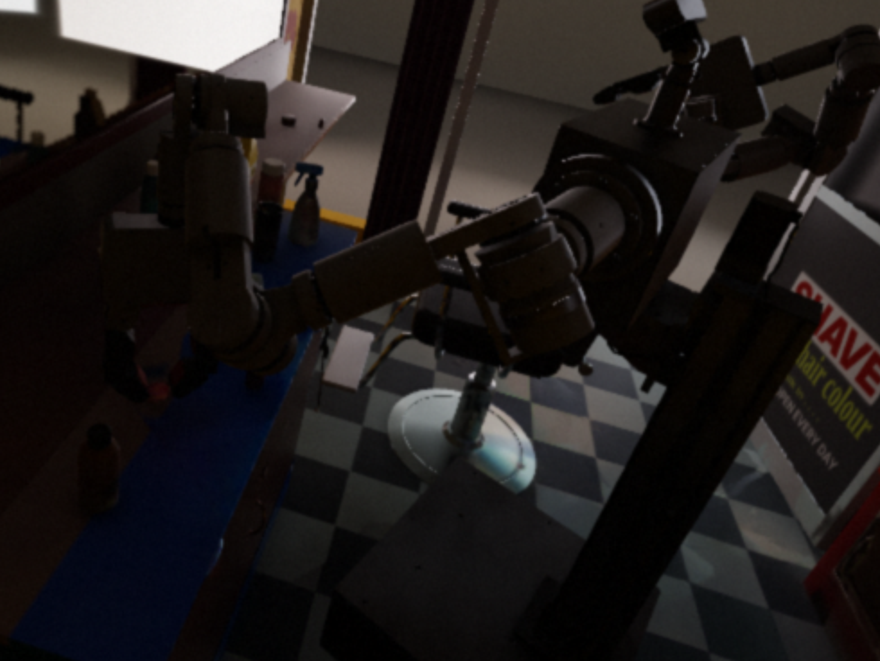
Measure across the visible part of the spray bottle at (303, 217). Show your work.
Actual size ≈ 12.3 cm
Opposite edges: (303, 192), (303, 245)
Apparent size = 245 - 192 = 53 px
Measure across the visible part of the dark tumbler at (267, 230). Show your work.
Actual size ≈ 13.5 cm
Opposite edges: (263, 263), (271, 201)
Apparent size = √((271 - 263)² + (263 - 201)²) = 63 px
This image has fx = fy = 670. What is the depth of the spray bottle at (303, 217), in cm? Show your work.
Distance from the camera = focal length × actual size / apparent size = 670 × 12.3 / 53 = 155.5 cm
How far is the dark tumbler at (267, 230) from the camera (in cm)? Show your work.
Distance from the camera = focal length × actual size / apparent size = 670 × 13.5 / 63 = 143.6 cm
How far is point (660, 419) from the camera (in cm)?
102.0
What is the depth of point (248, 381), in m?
1.087
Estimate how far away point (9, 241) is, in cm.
119.9
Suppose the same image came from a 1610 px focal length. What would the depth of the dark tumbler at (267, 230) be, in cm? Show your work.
Distance from the camera = focal length × actual size / apparent size = 1610 × 13.5 / 63 = 345.0 cm
